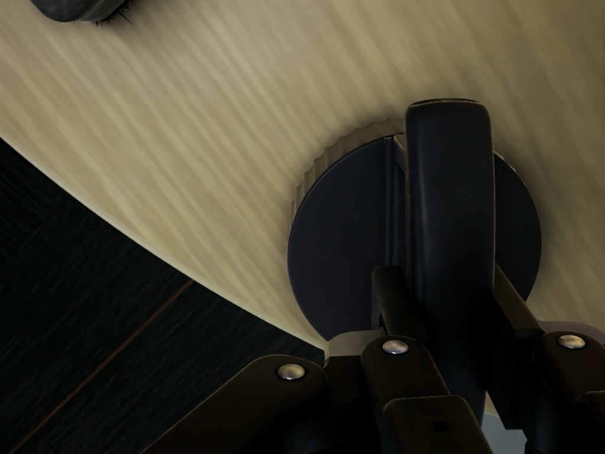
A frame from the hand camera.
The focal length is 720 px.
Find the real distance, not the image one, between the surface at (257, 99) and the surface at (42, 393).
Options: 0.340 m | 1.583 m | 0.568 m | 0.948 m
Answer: 0.948 m
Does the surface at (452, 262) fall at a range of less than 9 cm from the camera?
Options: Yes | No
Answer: No
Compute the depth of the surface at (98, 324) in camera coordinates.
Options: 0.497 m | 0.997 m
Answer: 0.997 m
